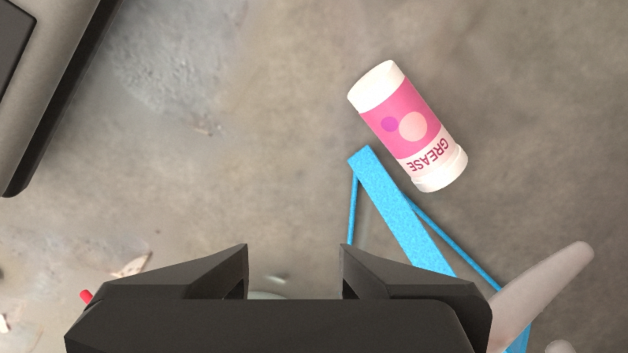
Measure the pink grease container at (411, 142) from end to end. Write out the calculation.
Actual size ≈ 22.6 cm
Edge pixels: (366, 74), (450, 182)
Size in pixels = sqrt((450 - 366)^2 + (182 - 74)^2) = 137 px
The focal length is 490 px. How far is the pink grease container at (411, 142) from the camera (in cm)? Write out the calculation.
Distance from the camera = focal length * actual size / size in pixels = 490 * 22.6 / 137 = 80.8 cm
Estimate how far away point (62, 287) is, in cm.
101.7
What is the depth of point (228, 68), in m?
0.823
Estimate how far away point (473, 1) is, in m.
0.777
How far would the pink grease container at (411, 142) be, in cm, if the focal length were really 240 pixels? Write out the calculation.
Distance from the camera = focal length * actual size / size in pixels = 240 * 22.6 / 137 = 39.6 cm
